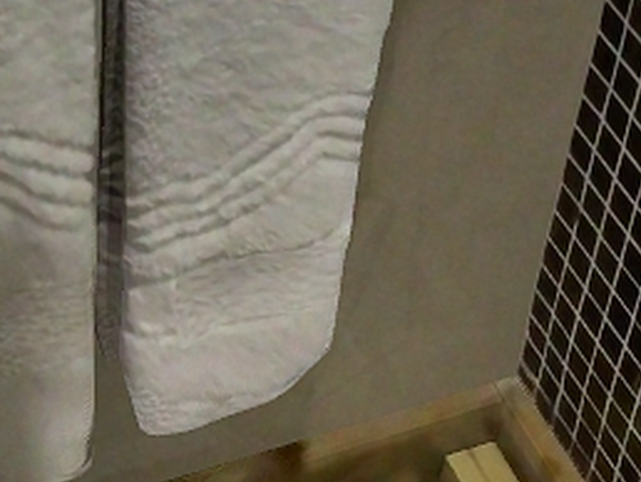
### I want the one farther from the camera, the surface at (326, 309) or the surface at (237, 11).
surface at (326, 309)

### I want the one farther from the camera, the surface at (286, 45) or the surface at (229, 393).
surface at (229, 393)

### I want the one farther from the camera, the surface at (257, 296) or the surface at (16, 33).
surface at (257, 296)

